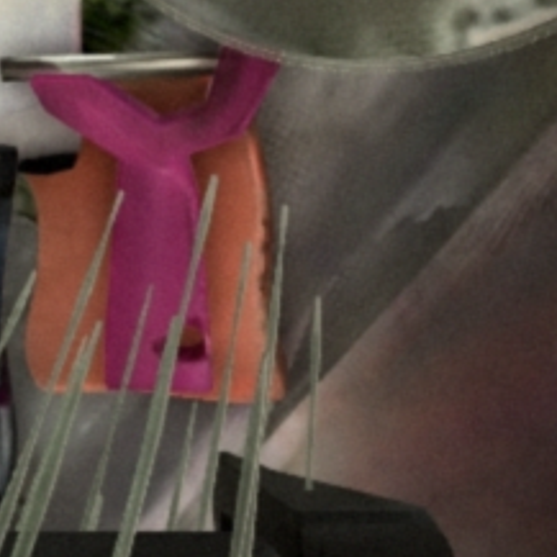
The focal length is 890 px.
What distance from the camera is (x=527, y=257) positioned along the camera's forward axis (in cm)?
26.9

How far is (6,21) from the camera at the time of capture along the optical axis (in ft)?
0.767

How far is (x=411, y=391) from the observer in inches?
11.12

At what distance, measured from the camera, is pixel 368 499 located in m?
0.129

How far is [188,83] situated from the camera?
9.93 inches

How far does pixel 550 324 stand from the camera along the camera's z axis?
0.244 m

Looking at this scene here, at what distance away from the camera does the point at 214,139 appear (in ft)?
0.822

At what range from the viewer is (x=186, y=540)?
11.0 centimetres

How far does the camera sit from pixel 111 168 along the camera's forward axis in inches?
10.40
